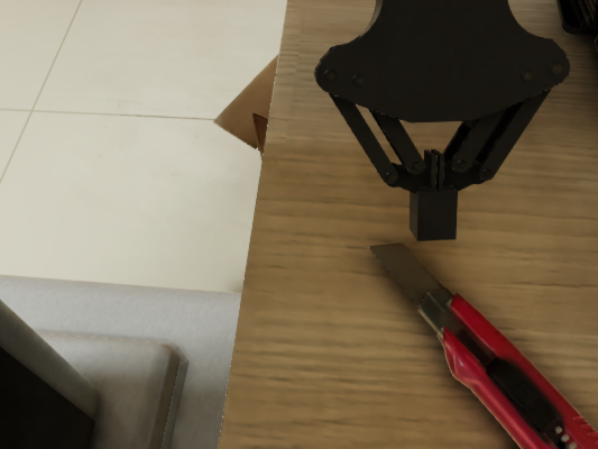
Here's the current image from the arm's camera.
Please give distance of the surface at x=176, y=317 from the utility knife at x=508, y=369. Round it.
Answer:
57 centimeters
Please give distance of the surface at x=487, y=335 from the surface at x=159, y=362. Round it.
Answer:
51 centimeters
Please give distance of the surface at x=139, y=442 from the surface at x=176, y=346. Round it.
Answer:
13 centimeters
Please give distance of the surface at x=121, y=431 from the surface at x=83, y=425. Round it.
Answer:
5 centimeters
depth check: the surface at x=487, y=335 beyond the surface at x=121, y=431? Yes or no?
Answer:
no
For this image, determine the depth of the surface at x=139, y=442. Round it.
Answer:
64 centimeters
Range to the utility knife at x=508, y=369? Round it.
Answer:
25 centimeters
I'd like the distance from the camera to the surface at x=83, y=425. Round it.
Answer:
62 centimeters
